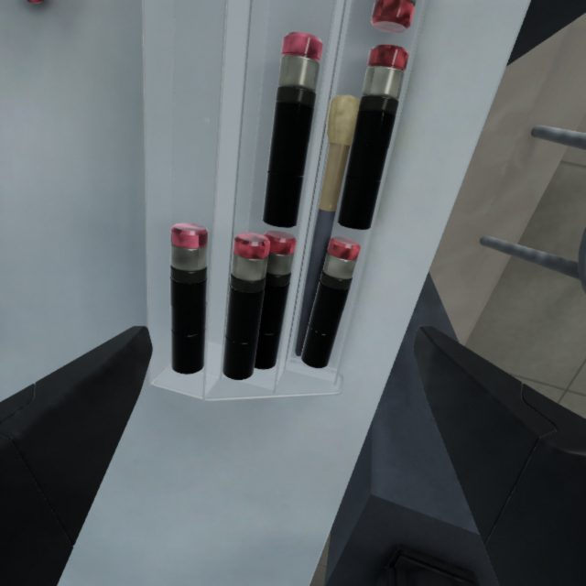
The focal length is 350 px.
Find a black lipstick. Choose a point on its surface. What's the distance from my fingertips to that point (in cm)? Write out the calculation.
Where the fingertips would meet: pixel (282, 339), depth ~ 11.6 cm
Black lipstick: pixel (281, 200), depth ~ 17.2 cm
Ahead = object depth - fingertip depth = 17.2 - 11.6 = 5.6 cm
Right of the fingertips ~ -0.2 cm
Down from the fingertips ~ -6.0 cm
Distance = sqrt(ahead**2 + right**2 + down**2) = sqrt(5.6**2 + (-0.2)**2 + (-6.0)**2) = 8.2 cm
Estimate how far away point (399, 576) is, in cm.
28.0
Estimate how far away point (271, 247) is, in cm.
18.1
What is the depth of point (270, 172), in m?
0.171
